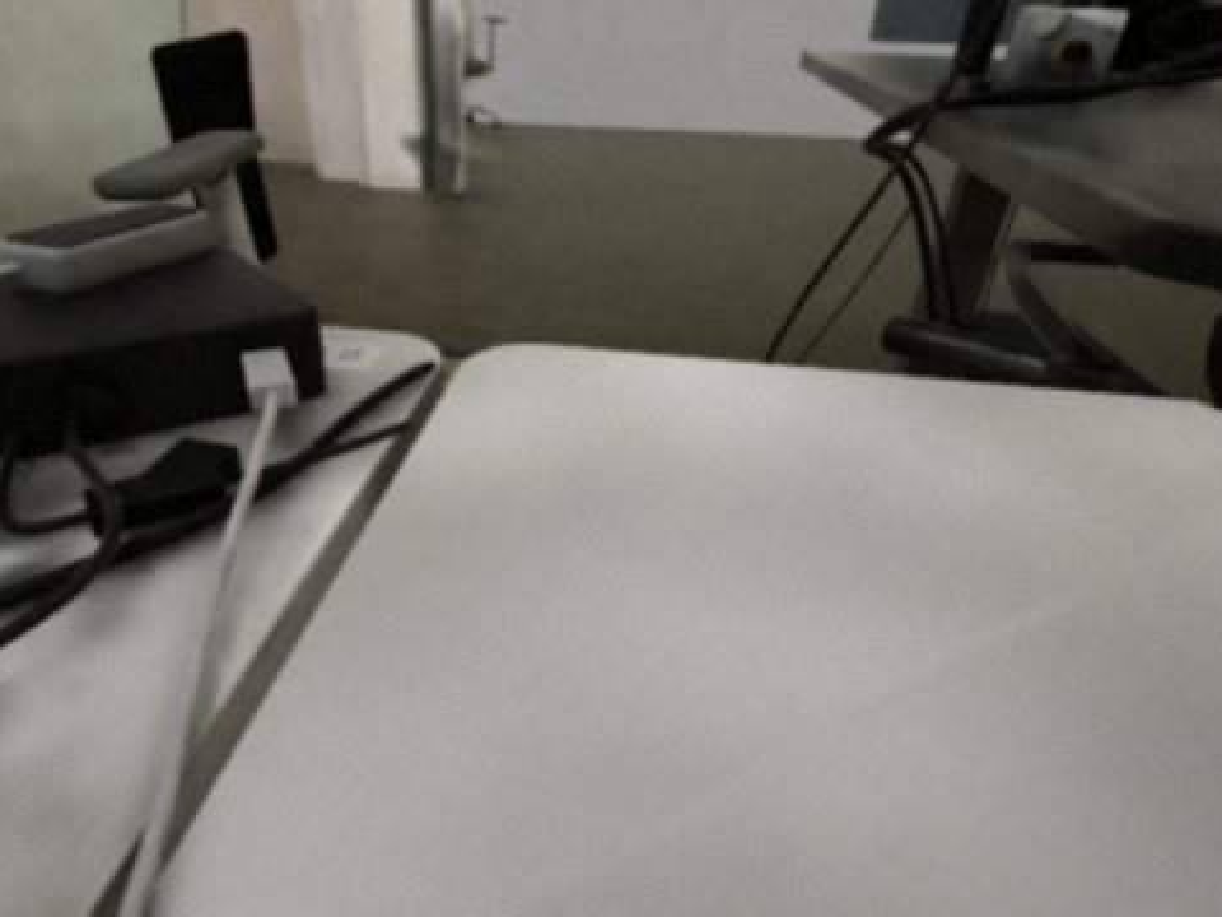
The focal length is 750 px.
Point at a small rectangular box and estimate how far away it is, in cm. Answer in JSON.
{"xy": [90, 255], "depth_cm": 31.0}
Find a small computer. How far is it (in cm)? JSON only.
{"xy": [215, 301], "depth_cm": 30.8}
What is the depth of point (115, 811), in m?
0.16
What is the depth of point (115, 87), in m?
1.12
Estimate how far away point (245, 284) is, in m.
0.33
